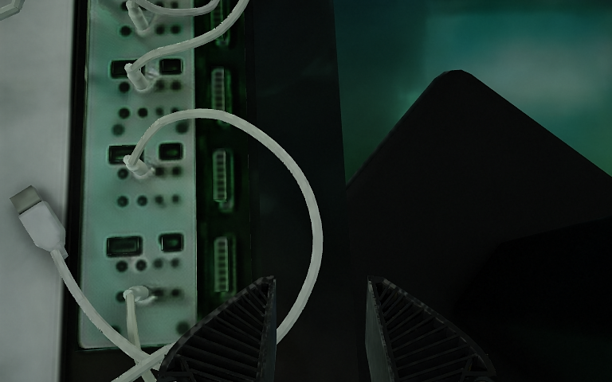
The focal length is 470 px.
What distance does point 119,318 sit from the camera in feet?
0.790

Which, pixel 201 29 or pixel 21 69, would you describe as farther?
pixel 201 29

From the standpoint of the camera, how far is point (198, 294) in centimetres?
26.0

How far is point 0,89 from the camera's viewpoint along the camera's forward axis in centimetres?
25.6

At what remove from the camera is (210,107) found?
0.281m

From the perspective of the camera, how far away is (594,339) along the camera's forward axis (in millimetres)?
381

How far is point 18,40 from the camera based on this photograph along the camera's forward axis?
262 millimetres

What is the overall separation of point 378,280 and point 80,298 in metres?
0.142

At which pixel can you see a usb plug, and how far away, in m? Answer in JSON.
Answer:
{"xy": [37, 225], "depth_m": 0.233}

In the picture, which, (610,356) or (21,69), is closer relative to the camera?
(21,69)

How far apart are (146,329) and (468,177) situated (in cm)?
64.7

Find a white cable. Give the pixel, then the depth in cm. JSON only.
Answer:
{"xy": [300, 181], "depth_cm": 19.2}

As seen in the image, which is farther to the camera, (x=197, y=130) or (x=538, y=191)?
(x=538, y=191)

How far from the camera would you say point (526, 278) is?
554 millimetres

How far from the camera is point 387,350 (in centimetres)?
11.4

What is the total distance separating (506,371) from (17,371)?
68.2 cm

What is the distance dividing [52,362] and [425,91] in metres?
0.738

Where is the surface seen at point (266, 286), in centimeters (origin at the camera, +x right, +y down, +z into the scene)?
(-1.2, 2.9, 14.1)

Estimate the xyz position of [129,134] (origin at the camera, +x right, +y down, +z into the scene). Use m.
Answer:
(-0.098, -0.031, 0.259)
